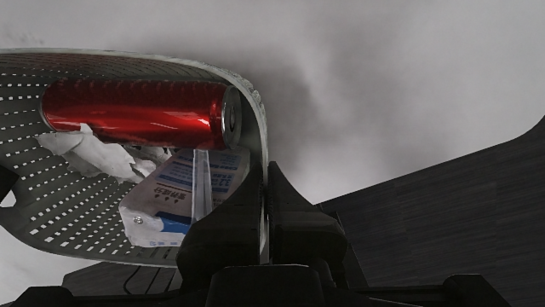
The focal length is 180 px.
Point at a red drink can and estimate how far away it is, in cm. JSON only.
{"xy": [149, 101], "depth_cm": 13.2}
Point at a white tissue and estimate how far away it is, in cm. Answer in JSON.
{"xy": [80, 153], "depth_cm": 14.8}
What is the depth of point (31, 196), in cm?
15.7
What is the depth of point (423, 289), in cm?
6.2
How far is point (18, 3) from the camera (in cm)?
16.9
